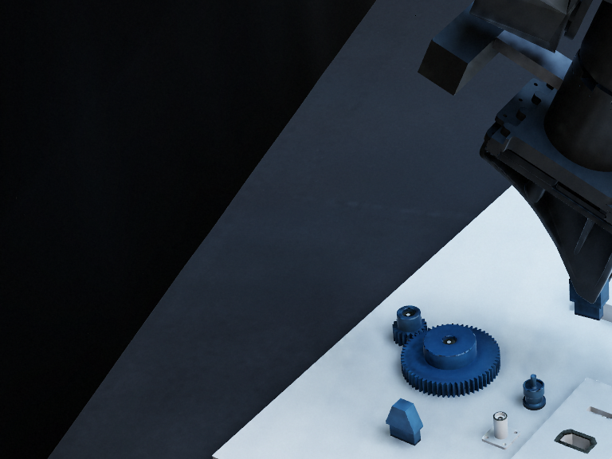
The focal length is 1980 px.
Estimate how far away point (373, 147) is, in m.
1.469
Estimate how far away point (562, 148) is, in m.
1.121
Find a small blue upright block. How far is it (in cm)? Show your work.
Position in the image: (407, 421)
Edges: (389, 414), (421, 427)
Size in pixels = sqrt((421 - 389)^2 + (427 - 414)^2) = 35 px
True size: about 2.1 cm
Distance from the camera = focal length * true size / size in pixels = 1980 * 2.1 / 35 = 118.8 cm
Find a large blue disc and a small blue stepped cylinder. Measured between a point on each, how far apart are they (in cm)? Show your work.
Large blue disc: at (421, 362), depth: about 122.4 cm
Small blue stepped cylinder: at (530, 392), depth: about 118.7 cm
Difference across the image: about 6.7 cm
Depth difference = 122.4 - 118.7 = 3.7 cm
Total distance = sqrt(difference across the image^2 + depth difference^2) = sqrt(6.7^2 + 3.7^2) = 7.7 cm
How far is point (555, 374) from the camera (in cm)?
122.3
